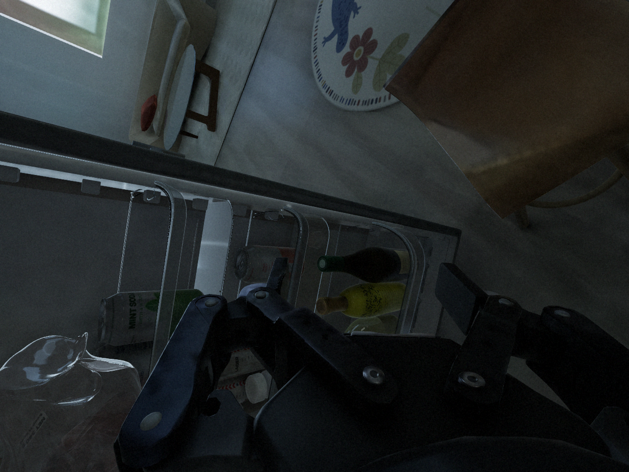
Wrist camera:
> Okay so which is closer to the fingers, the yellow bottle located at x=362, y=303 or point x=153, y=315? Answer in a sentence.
It's point x=153, y=315 that's closer.
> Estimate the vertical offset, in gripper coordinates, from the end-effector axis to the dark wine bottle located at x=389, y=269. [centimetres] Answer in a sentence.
It's 16.4 cm down.
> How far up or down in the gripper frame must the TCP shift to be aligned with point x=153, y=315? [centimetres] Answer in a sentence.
Go 13.6 cm down.
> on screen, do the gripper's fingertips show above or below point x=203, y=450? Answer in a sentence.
The gripper's fingertips appear above point x=203, y=450 in the frame.
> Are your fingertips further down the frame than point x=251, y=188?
Yes.
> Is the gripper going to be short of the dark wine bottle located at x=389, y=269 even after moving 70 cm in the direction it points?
no
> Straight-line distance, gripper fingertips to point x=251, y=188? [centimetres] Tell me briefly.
roughly 31.4 cm
